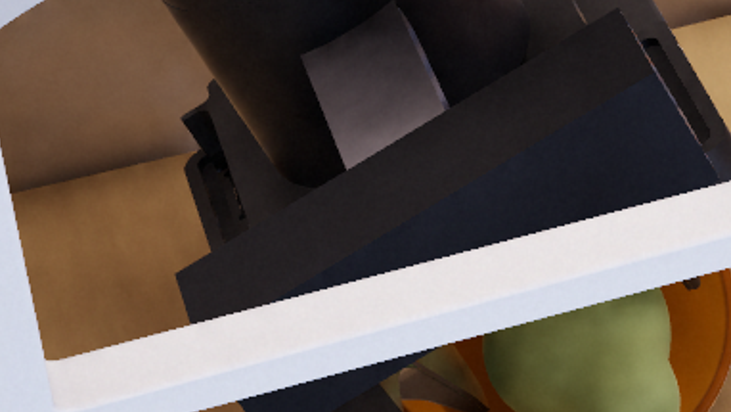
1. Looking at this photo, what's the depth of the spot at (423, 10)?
0.761 m.
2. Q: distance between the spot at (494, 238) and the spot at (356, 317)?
0.290 m.
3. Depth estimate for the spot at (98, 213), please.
0.920 m.
